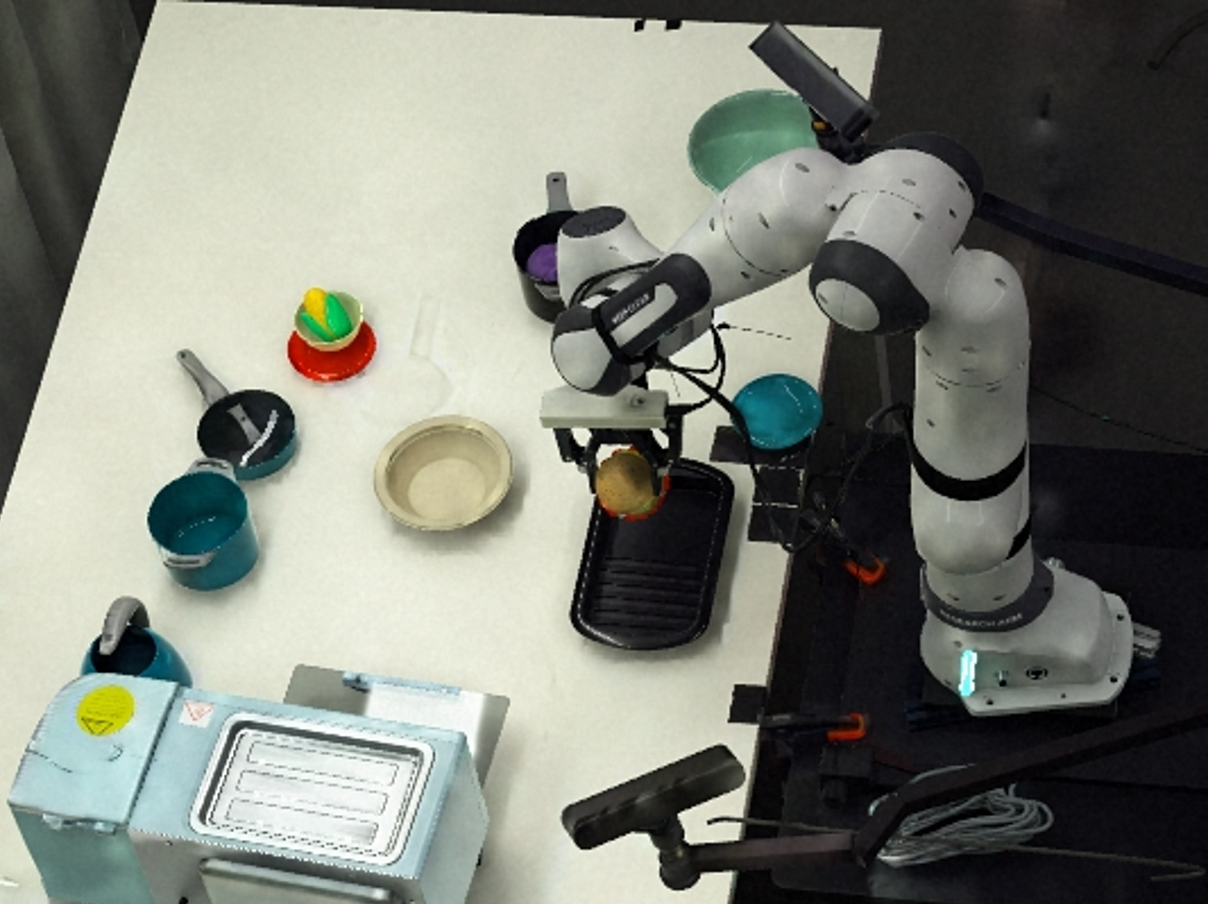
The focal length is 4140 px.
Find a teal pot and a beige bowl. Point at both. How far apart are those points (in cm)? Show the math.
Teal pot: at (191, 540), depth ≈ 468.1 cm
Beige bowl: at (436, 461), depth ≈ 469.9 cm
Gap across the image ≈ 29.1 cm
Depth gap = 469.9 − 468.1 = 1.8 cm
Straight-line distance = √(gap across the image² + depth gap²) = √(29.1² + 1.8²) = 29.2 cm
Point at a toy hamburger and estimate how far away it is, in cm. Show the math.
Location: (619, 495)
Edge pixels: (600, 464), (657, 509)
Size in the image = √((657 − 600)² + (509 − 464)²) = 73 px
Actual size ≈ 8.2 cm
Distance = focal length × actual size ÷ size in the image = 4140 × 8.2 ÷ 73 = 465.0 cm
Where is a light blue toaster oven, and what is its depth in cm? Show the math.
Location: (112, 748)
Edge pixels: (11, 785), (485, 785)
Size in the image = 485 − 11 = 474 px
Actual size ≈ 48.7 cm
Distance = focal length × actual size ÷ size in the image = 4140 × 48.7 ÷ 474 = 425.4 cm
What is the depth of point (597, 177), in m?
4.920
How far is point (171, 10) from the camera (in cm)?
518.5
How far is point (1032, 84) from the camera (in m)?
5.927
